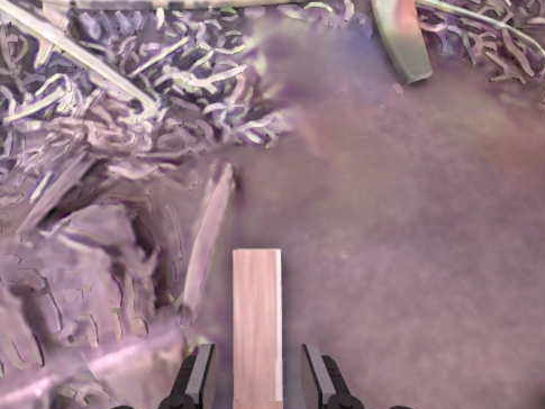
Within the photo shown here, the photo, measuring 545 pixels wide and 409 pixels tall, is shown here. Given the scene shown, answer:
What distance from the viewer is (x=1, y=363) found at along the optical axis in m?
0.164

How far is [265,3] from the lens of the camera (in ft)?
0.729

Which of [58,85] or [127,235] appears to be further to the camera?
[58,85]

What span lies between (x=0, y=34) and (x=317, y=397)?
0.326 meters

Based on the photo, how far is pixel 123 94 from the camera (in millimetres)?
234

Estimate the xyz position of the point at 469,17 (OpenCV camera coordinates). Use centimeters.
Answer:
(13.0, -12.6, 21.4)

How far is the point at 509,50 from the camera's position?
20.2cm

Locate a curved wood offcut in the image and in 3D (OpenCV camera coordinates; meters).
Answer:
(390, 8), at (0.076, -0.128, 0.204)

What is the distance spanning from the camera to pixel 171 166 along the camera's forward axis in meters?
0.209

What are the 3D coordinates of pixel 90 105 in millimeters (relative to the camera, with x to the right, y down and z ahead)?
(-145, -79, 240)

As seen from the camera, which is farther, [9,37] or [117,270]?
[9,37]

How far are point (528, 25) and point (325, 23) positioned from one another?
0.448 feet

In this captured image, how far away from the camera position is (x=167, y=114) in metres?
0.227

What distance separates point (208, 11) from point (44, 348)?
238 mm

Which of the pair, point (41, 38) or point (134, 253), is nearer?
point (134, 253)

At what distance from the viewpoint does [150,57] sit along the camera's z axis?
23.0cm

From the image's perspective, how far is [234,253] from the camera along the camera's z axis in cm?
16.8

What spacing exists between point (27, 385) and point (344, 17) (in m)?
0.290
